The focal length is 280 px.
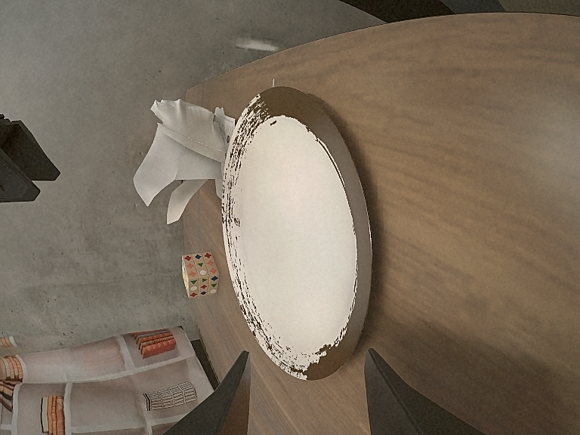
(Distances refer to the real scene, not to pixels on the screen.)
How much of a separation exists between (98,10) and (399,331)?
86.7cm

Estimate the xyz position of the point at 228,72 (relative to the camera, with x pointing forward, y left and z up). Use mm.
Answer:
(356, 87, 205)

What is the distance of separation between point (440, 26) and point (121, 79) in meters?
0.735

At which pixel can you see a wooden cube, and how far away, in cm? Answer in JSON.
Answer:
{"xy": [202, 277], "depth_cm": 45.2}

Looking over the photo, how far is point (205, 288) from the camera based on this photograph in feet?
1.549

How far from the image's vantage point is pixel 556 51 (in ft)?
0.187

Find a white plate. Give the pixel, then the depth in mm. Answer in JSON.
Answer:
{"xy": [288, 247], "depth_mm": 244}

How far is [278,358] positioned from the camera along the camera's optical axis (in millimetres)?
258

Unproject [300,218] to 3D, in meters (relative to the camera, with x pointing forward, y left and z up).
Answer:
(0.221, -0.009, -0.001)

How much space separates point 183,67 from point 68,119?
0.336 metres

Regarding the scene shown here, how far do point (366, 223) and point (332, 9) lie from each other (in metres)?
0.935

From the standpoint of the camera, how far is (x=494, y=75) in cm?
8.4

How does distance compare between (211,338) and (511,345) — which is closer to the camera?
(511,345)

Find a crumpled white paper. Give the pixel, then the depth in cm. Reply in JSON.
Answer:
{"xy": [192, 152], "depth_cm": 31.3}

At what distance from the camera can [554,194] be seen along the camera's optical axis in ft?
0.231

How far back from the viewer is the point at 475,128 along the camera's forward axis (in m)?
0.097

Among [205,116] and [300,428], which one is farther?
[205,116]

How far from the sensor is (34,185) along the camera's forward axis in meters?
0.164

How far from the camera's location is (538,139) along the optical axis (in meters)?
0.073
